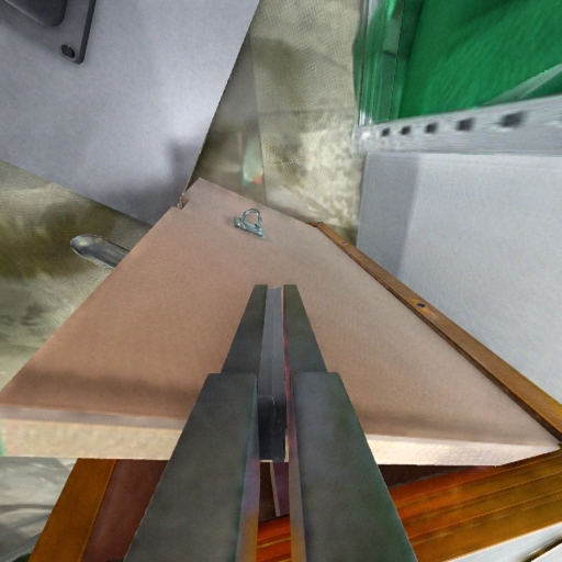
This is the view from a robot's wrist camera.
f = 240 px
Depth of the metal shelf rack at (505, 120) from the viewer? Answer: 17.9 cm from the camera.
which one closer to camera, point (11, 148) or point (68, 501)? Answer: Point (68, 501) is the nearer one.
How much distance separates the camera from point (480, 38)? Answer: Somewhere near 18.9 cm.
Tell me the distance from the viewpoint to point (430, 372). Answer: Approximately 12.1 cm.
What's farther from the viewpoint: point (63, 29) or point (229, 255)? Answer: Point (63, 29), by depth.
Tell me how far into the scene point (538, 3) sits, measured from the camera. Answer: It's roughly 14.9 cm from the lens.
